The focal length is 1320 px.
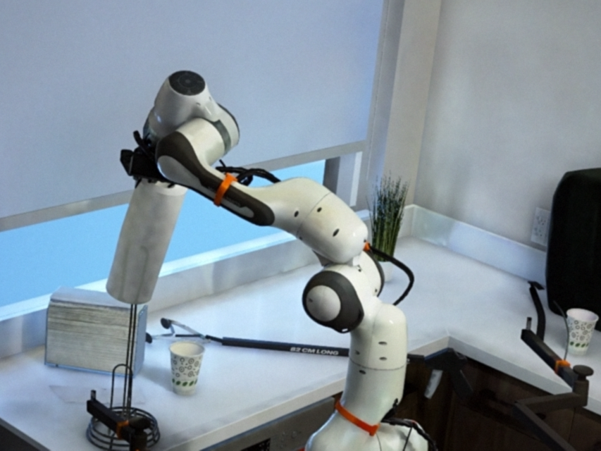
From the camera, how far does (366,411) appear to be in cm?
247.3

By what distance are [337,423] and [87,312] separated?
0.97 meters

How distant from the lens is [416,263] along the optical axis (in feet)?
14.01

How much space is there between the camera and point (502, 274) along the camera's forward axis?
4255 millimetres

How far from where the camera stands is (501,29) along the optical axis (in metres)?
4.16

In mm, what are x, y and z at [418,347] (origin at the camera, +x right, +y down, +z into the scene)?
(326, 337, 3647)

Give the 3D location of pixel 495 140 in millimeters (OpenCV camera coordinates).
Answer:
(630, -274, 4246)

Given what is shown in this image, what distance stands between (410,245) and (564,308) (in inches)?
25.87

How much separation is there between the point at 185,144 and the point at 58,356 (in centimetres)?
105.1

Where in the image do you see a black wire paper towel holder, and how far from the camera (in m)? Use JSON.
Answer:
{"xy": [127, 408], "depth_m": 2.971}

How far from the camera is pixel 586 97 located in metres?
4.00

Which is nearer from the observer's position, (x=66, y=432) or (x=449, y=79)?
(x=66, y=432)

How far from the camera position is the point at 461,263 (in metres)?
4.31

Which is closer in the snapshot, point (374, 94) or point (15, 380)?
point (15, 380)

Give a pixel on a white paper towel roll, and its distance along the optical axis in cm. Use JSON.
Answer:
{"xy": [130, 262], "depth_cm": 279.9}

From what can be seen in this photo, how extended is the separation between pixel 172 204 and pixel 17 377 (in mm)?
769

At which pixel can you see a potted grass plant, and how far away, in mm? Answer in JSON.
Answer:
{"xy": [382, 239], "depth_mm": 4023}

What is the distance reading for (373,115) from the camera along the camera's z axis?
4320 millimetres

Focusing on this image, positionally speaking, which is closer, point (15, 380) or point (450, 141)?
point (15, 380)

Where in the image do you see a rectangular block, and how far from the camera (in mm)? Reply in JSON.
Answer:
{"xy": [93, 295], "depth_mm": 3276}

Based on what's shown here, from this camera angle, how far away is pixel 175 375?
3.21 metres

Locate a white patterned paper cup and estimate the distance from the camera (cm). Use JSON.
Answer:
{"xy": [190, 361], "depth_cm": 318.6}
